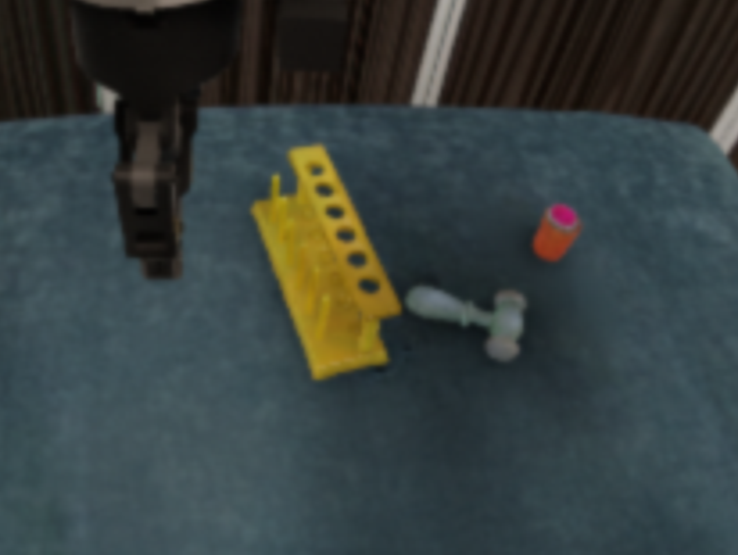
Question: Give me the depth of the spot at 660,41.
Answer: I'd say 1018 millimetres.

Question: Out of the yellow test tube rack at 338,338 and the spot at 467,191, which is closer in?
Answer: The yellow test tube rack at 338,338 is closest.

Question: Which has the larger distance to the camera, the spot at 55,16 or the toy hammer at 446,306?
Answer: Probably the spot at 55,16.

